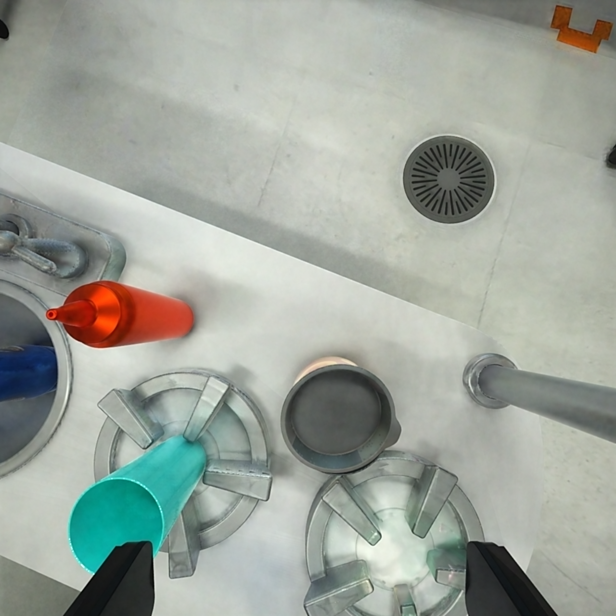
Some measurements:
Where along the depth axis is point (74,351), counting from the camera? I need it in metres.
roughly 0.221 metres
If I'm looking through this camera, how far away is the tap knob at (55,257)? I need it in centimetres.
roughly 18.7 centimetres
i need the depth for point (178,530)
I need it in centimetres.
roughly 18.6 centimetres
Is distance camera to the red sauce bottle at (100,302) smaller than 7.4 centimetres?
no
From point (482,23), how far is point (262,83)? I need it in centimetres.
roughly 60.0 centimetres
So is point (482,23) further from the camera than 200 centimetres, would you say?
no
